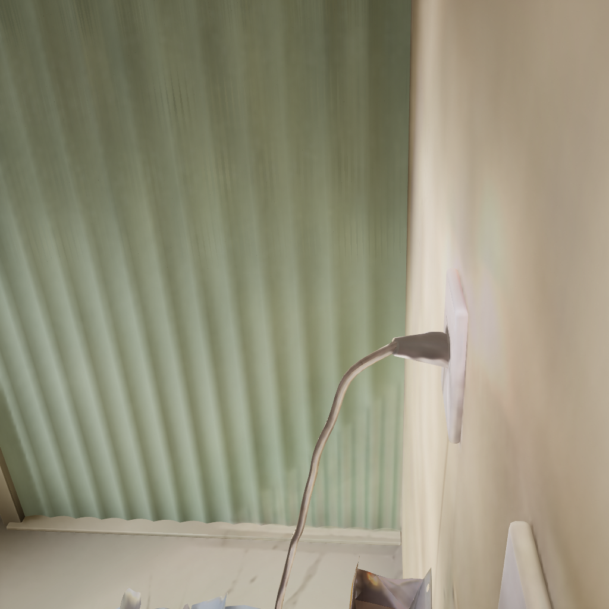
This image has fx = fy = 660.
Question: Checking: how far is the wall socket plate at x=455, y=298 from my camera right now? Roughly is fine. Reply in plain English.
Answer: Somewhere near 43 centimeters.

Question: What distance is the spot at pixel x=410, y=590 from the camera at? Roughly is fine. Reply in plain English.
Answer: It's roughly 52 centimeters from the lens.

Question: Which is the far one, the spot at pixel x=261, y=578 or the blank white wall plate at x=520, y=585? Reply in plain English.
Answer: It's the spot at pixel x=261, y=578.

